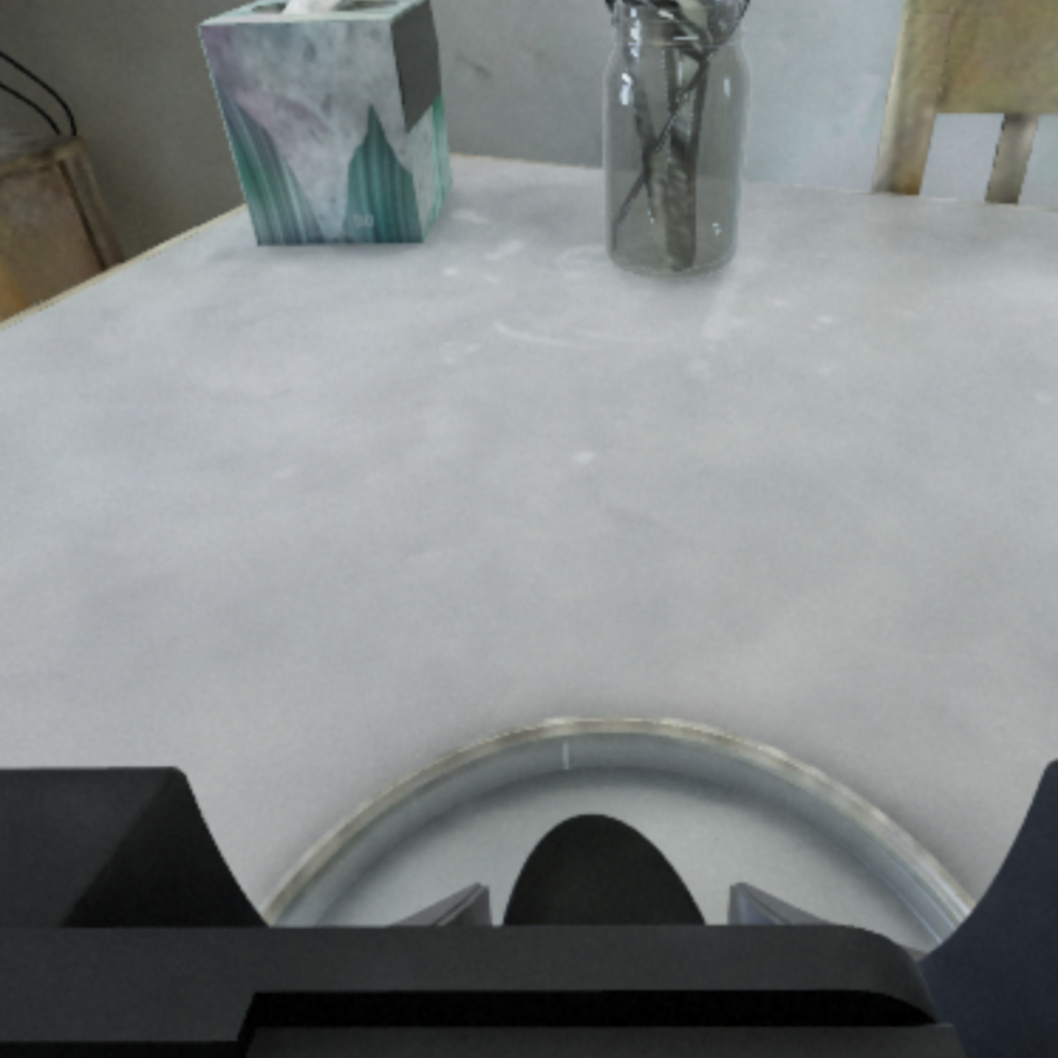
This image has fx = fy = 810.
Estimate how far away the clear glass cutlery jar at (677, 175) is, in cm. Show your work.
Actual size ≈ 13.3 cm
Endpoints: (677, 8), (677, 279)
Size in pixels = 279 − 8 = 271 px
Depth = focal length × actual size / size in pixels = 810 × 13.3 / 271 = 39.8 cm
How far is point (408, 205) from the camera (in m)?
0.507
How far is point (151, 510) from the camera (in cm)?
31.1
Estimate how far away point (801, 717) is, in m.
0.227
